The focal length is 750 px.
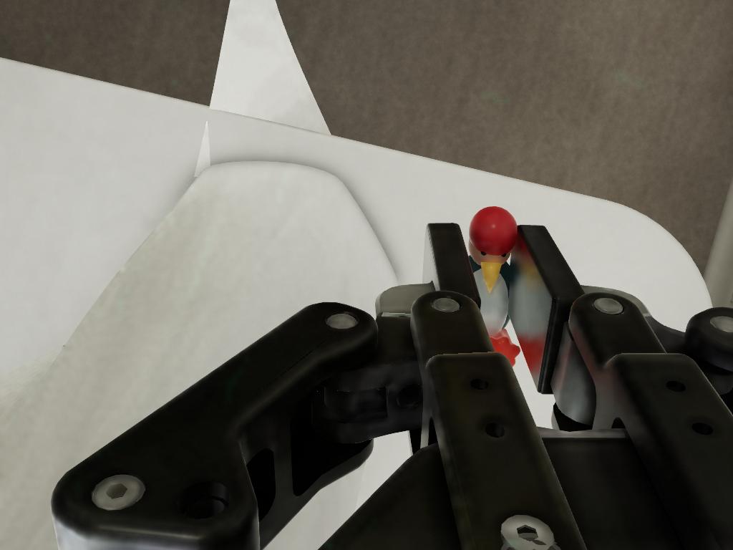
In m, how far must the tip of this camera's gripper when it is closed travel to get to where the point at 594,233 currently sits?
0.22

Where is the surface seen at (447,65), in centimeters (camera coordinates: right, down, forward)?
(11.7, -30.2, 108.4)

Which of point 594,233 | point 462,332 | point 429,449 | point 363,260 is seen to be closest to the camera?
point 429,449

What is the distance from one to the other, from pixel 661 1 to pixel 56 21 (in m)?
0.86

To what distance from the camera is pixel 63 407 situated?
21.8 cm

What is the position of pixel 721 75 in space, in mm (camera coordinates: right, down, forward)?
(526, -295, 1113)

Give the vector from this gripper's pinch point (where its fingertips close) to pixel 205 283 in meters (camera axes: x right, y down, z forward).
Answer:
(-0.083, 0.005, 0.093)

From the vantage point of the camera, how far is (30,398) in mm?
236

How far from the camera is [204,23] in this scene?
1.05 metres

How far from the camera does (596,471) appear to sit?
0.313ft

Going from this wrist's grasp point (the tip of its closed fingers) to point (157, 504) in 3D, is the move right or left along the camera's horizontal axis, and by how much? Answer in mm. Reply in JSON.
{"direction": "left", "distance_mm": 50}

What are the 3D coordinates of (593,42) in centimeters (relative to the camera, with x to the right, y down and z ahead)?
(32.9, -33.8, 109.3)

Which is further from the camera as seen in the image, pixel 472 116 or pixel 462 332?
pixel 472 116

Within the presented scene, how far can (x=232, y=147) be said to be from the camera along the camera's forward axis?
0.35 m

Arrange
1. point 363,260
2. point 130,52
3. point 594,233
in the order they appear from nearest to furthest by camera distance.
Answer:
point 363,260
point 594,233
point 130,52

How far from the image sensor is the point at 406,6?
106.7 centimetres

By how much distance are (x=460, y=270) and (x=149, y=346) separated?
127 millimetres

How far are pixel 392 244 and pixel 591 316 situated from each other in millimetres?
245

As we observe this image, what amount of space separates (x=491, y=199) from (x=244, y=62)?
0.13 meters

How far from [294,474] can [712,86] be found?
3.822 ft

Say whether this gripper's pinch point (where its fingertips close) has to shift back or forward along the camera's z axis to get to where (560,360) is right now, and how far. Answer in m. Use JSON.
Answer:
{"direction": "back", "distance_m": 0.035}

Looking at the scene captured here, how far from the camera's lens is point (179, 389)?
22.2 centimetres

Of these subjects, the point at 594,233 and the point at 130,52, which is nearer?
the point at 594,233

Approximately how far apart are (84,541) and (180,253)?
21.1 centimetres

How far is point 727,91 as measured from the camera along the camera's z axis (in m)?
1.12

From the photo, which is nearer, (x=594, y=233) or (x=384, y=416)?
(x=384, y=416)

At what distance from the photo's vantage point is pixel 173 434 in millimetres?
96
